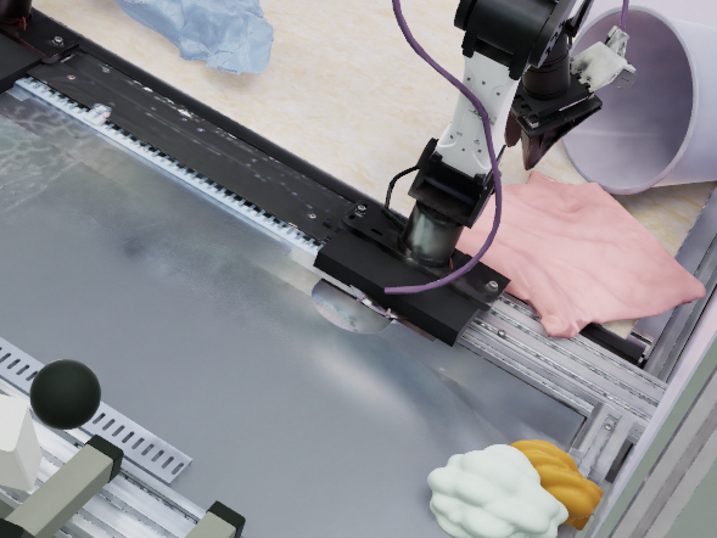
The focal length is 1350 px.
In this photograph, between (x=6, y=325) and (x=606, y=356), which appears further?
(x=606, y=356)

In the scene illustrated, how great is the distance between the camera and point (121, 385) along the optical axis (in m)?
1.291

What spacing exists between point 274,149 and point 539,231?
1.122ft

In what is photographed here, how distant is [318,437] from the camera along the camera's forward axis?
4.320 ft

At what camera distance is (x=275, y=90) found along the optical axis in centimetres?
178.0

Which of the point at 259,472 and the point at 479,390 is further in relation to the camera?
the point at 479,390

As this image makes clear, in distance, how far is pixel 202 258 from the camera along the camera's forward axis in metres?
1.473

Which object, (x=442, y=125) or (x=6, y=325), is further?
(x=442, y=125)

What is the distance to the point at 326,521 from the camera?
48.74 inches

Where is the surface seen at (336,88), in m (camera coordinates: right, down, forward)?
(-0.030, -0.245, 1.831)

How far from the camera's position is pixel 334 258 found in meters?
1.505

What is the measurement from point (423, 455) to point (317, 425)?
0.109 meters

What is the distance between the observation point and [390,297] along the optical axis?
1.491 m

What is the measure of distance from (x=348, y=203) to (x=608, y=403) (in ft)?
1.276

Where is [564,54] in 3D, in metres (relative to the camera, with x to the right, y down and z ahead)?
(0.240, -0.250, 1.577)

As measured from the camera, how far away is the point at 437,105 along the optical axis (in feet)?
6.158

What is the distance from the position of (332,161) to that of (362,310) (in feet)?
0.744
